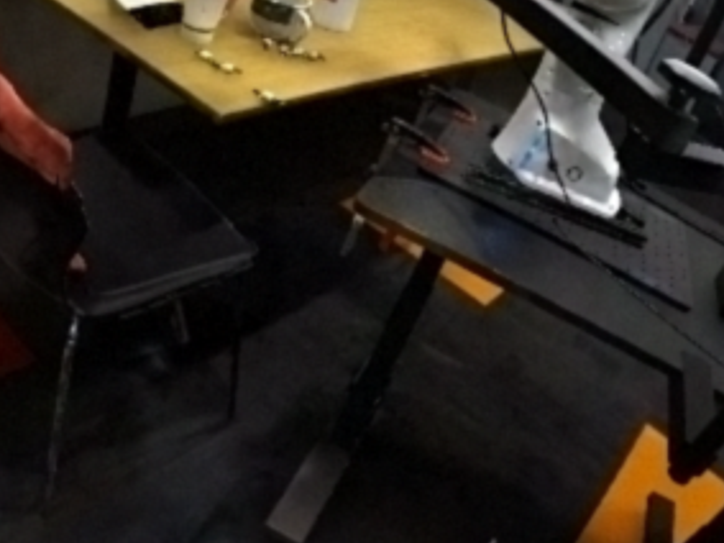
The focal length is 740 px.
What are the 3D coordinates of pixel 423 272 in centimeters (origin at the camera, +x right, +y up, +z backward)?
(10.5, -0.2, -127.0)

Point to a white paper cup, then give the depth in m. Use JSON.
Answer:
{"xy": [205, 14], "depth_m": 1.298}

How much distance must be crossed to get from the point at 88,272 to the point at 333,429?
0.614m

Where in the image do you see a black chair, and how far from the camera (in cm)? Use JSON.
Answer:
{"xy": [141, 262], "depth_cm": 122.5}

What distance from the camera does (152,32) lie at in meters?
1.318

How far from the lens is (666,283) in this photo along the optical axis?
3.424ft

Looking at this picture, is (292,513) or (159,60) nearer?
(159,60)

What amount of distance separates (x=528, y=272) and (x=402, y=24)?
110.1 centimetres

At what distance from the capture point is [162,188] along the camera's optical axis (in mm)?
1381

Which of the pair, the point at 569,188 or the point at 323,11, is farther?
the point at 323,11

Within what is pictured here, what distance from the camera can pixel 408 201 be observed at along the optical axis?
3.255 ft

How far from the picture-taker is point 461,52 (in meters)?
1.814

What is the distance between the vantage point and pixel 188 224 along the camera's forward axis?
1.324 m

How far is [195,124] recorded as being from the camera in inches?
100.50

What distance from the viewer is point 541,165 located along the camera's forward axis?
3.519 ft

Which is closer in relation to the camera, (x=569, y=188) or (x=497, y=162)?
(x=569, y=188)

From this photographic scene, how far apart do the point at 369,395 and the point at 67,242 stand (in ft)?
2.231

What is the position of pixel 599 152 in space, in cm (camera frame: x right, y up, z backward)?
(35.5, 17.5, -105.5)

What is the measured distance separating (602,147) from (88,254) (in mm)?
854
